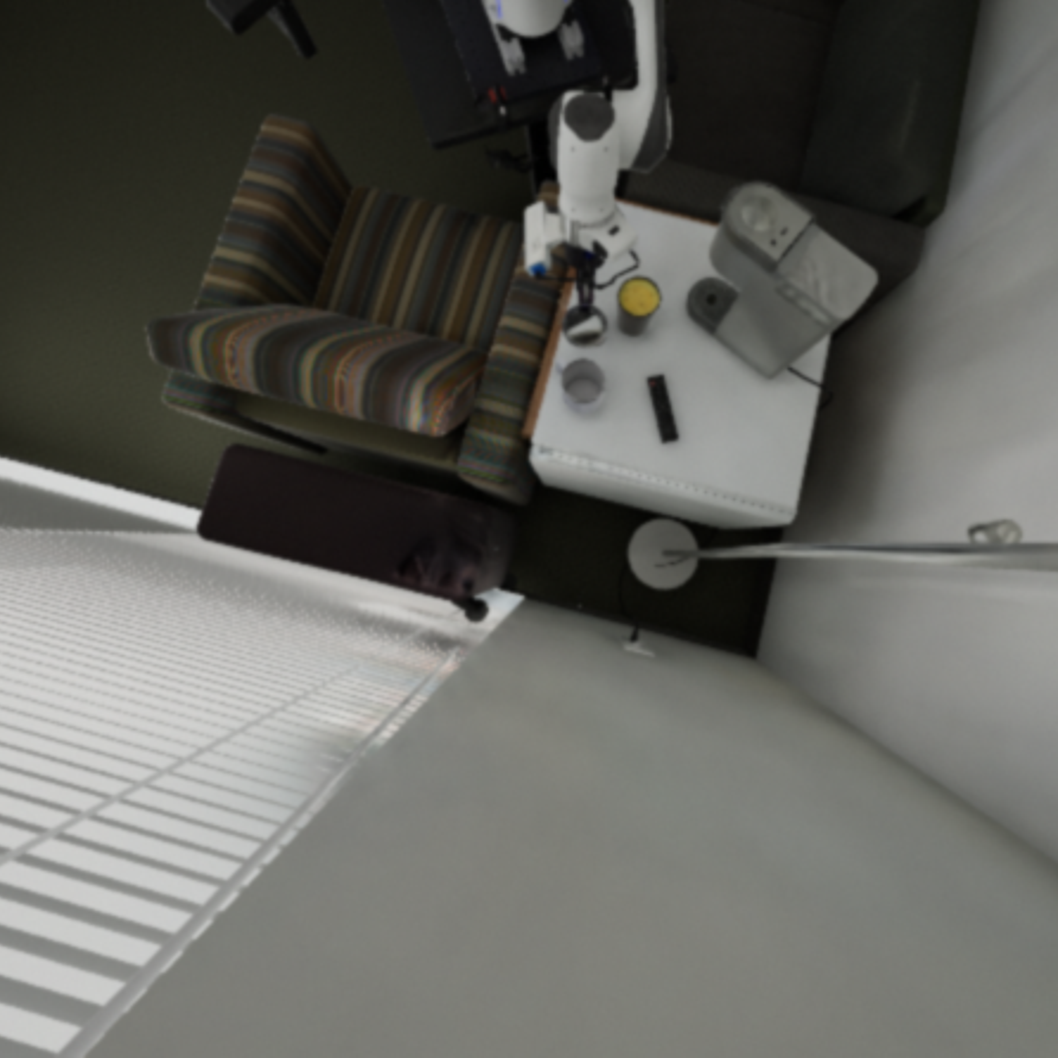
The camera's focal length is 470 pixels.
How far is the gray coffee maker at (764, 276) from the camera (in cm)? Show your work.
Actual span ≈ 26.6 cm
Opposite edges: (714, 235), (831, 332)
Span in the image = sqrt((831 - 714)^2 + (332 - 235)^2) = 152 px
Depth = focal length * actual span / span in the image = 470 * 26.6 / 152 = 82.2 cm
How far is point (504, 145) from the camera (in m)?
1.85
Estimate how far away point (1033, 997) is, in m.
0.33
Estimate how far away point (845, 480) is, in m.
1.29
